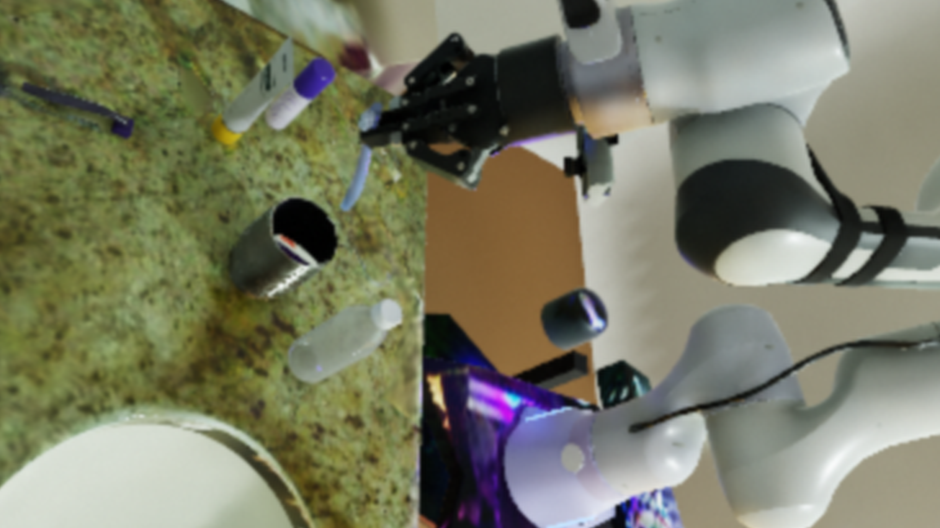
Does the width of the clear bottle near x=333, y=336 exceed 1.6 inches? True or false?
Answer: True.
Compute the norm of the vector from the silver cup near x=292, y=217 to the clear bottle near x=333, y=336. Give it in inches. Leave out the unit.
Answer: 5.7
Quick one: depth of the clear bottle near x=333, y=336? Give it in inches. Leave out the unit.
Answer: 30.3
